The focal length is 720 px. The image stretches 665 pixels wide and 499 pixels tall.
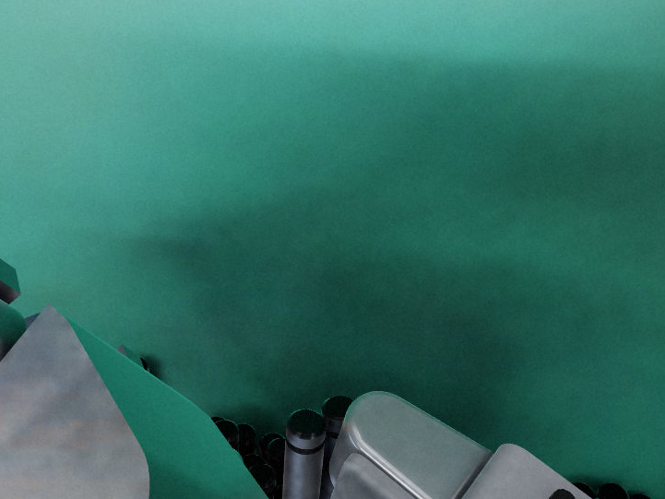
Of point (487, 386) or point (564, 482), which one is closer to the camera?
point (564, 482)

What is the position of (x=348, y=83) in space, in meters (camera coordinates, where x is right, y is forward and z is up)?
(0.003, 0.147, 0.034)

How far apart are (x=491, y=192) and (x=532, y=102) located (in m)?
0.021

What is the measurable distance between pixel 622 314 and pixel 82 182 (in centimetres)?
12.9

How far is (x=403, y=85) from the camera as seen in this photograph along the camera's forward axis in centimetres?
14.6

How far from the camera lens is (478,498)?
0.381 feet

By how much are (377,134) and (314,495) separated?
0.077 m

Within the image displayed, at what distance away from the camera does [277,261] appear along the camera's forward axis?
173mm

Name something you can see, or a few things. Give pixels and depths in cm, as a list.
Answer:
- dark rod (311, 433): 14.0 cm

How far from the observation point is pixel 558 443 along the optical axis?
0.197 m

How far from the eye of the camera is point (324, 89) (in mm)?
148

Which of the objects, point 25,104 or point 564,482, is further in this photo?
point 25,104

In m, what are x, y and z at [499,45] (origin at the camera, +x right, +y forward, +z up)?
(0.032, 0.140, 0.039)

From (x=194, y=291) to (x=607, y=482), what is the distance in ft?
0.403

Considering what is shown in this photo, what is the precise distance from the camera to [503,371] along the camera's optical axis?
185mm

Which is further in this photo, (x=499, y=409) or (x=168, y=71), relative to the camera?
(x=499, y=409)

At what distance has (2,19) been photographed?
0.146 m

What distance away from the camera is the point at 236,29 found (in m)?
0.143
